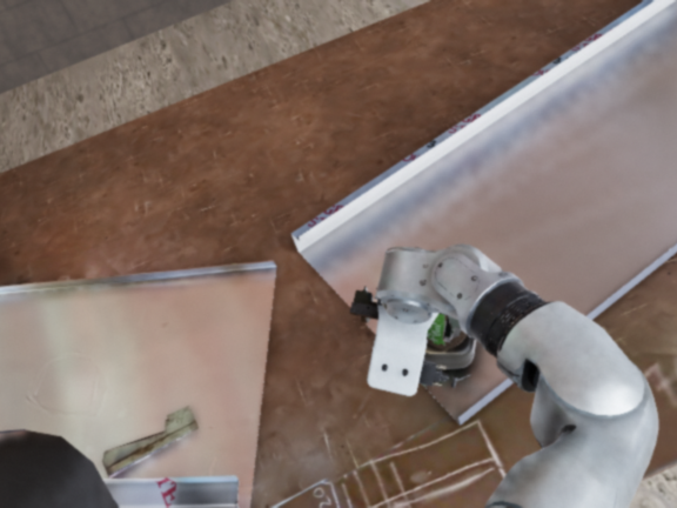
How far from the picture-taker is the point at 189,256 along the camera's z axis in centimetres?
93.8

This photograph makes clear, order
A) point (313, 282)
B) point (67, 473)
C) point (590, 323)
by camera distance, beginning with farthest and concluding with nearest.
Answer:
point (313, 282)
point (590, 323)
point (67, 473)

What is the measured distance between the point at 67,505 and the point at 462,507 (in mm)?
523

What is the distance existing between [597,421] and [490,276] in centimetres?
13.4

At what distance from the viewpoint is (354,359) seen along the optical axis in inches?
30.64

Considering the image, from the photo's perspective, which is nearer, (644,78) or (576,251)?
(576,251)

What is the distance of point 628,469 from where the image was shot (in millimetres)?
365

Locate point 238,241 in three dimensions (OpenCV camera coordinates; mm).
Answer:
(-150, -18, 938)

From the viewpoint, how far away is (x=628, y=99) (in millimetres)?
963

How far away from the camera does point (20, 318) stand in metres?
0.923

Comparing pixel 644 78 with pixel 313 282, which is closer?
pixel 313 282

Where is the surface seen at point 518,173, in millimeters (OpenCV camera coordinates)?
(259, -116, 913)

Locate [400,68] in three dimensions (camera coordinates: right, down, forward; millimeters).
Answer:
(109, -329, 1123)

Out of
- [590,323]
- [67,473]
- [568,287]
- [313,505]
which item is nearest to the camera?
[67,473]

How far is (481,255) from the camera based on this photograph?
0.501 m

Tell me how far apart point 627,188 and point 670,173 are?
0.063 meters

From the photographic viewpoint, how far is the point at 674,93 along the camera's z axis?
953mm

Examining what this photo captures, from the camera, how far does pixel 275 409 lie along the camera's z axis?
756 millimetres

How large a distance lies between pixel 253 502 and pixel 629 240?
55.8 centimetres

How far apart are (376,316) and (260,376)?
0.706 feet

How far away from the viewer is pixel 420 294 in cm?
51.8

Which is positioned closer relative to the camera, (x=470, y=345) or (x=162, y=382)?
(x=470, y=345)

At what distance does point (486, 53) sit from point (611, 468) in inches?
34.89
